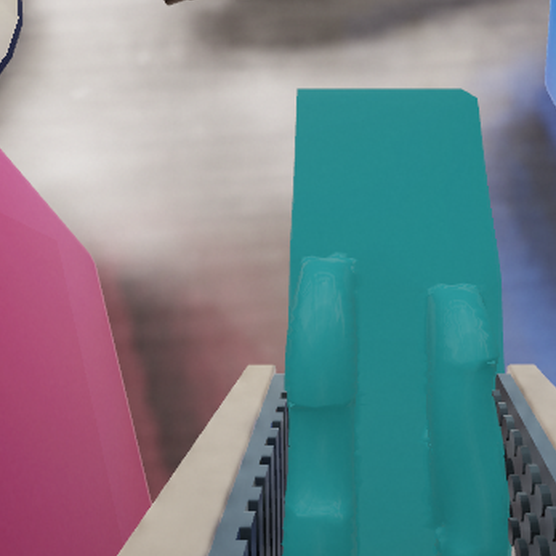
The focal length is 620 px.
Is the teal flat strip seen at x=410, y=314 more remote from the camera than the spot at x=88, y=468? Answer yes or no. No.
Is the spot at x=12, y=511 more remote from the camera than the spot at x=186, y=535? Answer yes or no. Yes.
Is the spot at x=281, y=516 more remote from the camera than the spot at x=135, y=467? Answer yes or no. No.
